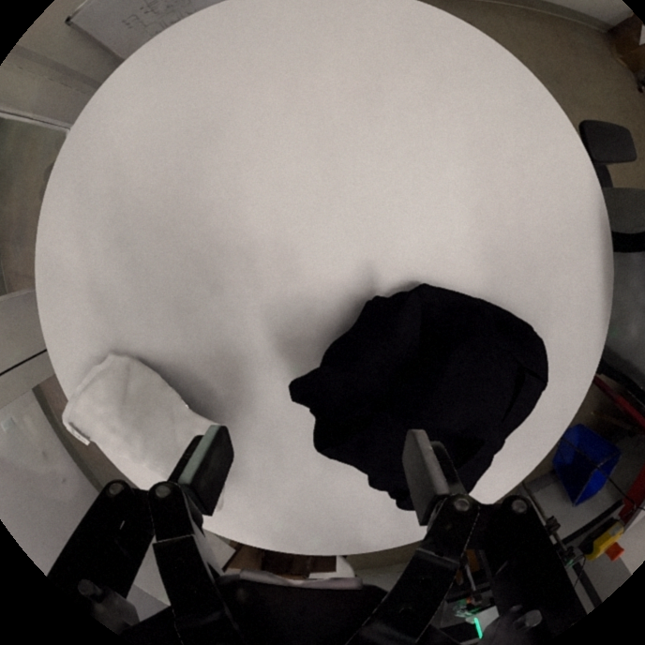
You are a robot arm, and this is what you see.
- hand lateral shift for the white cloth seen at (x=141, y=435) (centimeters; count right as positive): -22.1
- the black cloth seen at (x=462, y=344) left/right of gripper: right
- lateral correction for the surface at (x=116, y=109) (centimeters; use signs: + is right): -26.3
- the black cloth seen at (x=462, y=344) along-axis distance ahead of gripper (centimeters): 6.7
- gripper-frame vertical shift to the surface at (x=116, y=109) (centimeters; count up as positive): 25.8
